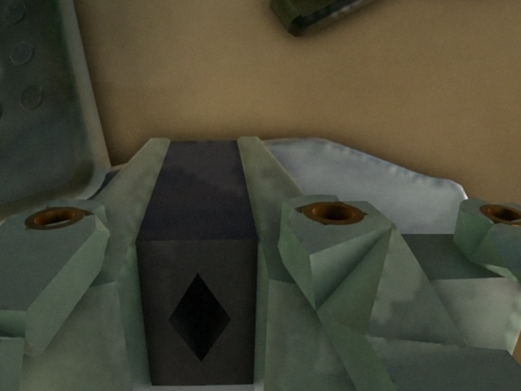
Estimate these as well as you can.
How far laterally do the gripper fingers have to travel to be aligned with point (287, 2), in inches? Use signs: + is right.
+0.7
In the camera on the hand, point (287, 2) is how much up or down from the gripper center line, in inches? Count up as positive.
+1.6
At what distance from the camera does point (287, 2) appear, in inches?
3.8
